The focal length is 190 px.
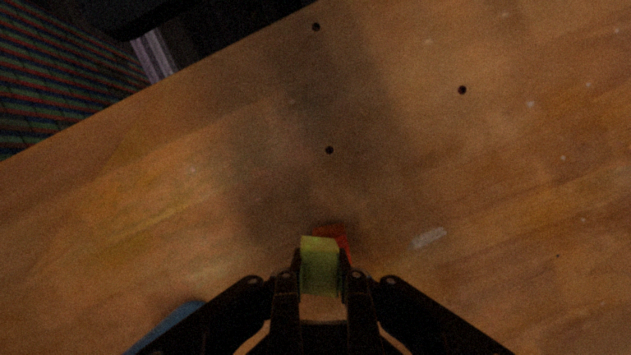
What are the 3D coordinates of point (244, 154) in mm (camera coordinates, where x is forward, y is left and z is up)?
(221, 83, 27)

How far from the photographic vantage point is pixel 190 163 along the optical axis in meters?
0.22

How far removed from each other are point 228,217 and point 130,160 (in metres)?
0.13

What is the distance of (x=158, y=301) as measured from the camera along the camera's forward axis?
0.24 m

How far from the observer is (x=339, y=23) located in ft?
0.68

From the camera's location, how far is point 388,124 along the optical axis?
0.703 feet

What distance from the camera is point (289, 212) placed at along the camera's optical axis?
0.23 metres

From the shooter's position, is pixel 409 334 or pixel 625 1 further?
pixel 625 1

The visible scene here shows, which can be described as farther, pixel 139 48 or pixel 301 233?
pixel 139 48

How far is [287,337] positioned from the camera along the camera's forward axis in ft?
0.22

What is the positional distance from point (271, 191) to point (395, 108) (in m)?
0.17

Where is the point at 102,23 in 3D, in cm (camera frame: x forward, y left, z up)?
(20.9, 23.6, 17.0)

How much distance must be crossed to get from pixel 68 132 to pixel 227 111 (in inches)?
7.52

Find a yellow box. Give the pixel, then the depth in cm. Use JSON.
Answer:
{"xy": [323, 262], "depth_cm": 13.6}

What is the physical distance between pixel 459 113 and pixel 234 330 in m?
0.28

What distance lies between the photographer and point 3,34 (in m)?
0.45

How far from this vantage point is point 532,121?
210 millimetres

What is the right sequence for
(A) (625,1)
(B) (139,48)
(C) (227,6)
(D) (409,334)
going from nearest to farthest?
(D) (409,334)
(A) (625,1)
(B) (139,48)
(C) (227,6)
